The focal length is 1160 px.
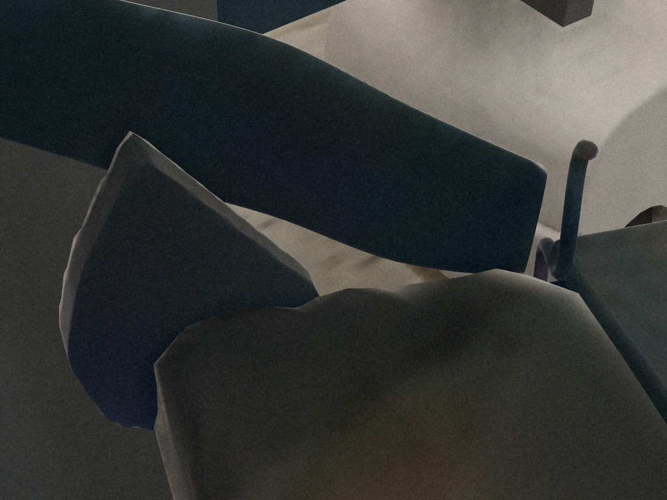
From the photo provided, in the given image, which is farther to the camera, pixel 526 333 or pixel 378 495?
pixel 526 333

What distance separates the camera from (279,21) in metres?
0.504

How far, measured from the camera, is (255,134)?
229mm

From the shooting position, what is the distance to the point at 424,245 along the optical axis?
0.873ft

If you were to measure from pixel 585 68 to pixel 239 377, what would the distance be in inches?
34.75

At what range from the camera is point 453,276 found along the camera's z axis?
1.192 metres

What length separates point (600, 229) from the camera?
1090 mm

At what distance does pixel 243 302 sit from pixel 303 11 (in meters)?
0.300

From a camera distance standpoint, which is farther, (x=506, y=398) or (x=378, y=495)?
(x=506, y=398)

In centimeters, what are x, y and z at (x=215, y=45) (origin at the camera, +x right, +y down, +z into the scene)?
(-2.1, -3.7, 21.1)

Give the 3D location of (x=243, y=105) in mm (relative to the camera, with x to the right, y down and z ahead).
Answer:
(-17, -28, 223)

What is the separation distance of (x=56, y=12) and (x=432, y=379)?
0.098 meters

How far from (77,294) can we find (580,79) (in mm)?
882

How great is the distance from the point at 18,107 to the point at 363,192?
77 millimetres

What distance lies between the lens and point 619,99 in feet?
3.363

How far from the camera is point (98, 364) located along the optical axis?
23.2 cm

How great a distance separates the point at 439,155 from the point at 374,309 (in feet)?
0.120

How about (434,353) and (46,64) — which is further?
(434,353)

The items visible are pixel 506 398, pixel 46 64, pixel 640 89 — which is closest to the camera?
pixel 46 64

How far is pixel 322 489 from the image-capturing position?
201 millimetres

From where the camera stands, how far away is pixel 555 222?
1068 mm

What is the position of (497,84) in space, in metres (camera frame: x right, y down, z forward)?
(0.151, -0.152, 1.060)

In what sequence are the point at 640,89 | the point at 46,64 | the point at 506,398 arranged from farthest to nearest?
the point at 640,89 > the point at 506,398 > the point at 46,64
